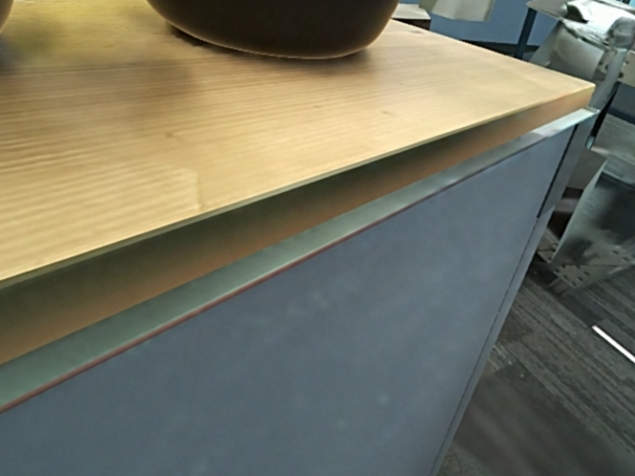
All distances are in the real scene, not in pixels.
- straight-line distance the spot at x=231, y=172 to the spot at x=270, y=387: 7.8 cm
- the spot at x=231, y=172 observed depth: 13.7 cm
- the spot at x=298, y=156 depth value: 15.1 cm
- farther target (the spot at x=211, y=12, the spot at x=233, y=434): The spot at x=211, y=12
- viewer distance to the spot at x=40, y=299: 9.8 cm
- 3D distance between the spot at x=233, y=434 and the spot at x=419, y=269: 10.8 cm
